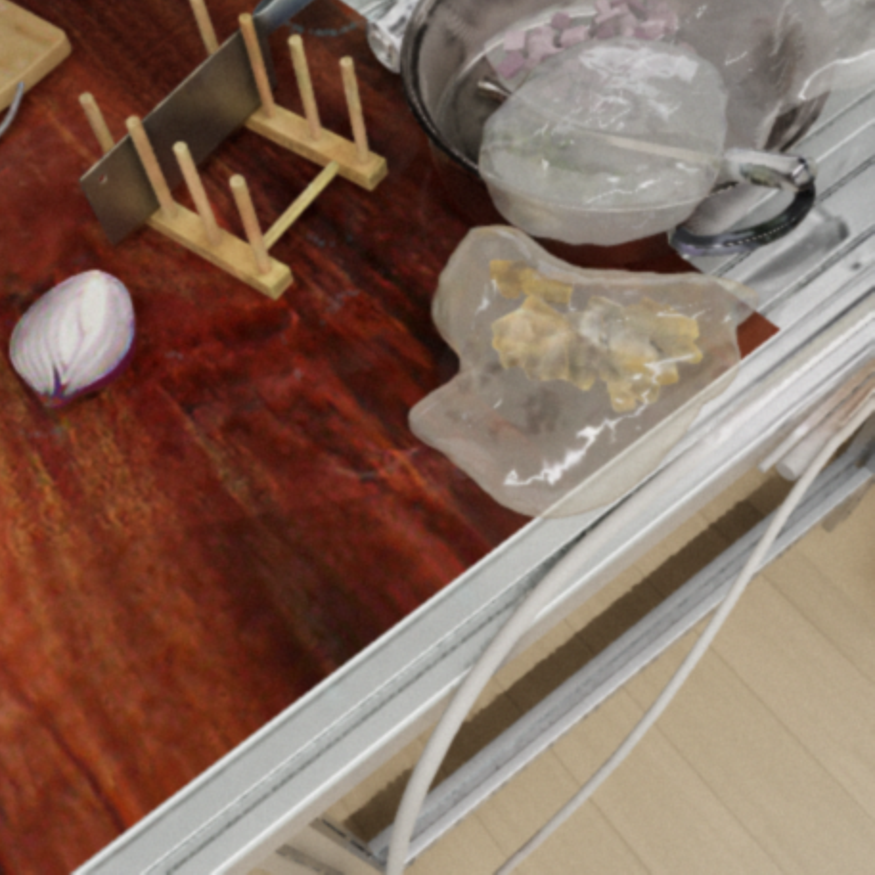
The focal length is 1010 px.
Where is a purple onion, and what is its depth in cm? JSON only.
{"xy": [73, 330], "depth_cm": 64.3}
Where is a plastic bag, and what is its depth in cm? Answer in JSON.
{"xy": [569, 397], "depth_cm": 54.6}
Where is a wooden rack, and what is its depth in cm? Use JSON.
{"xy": [261, 267], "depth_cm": 67.0}
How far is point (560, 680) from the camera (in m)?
1.271
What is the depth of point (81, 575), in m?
0.602
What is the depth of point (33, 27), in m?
0.825
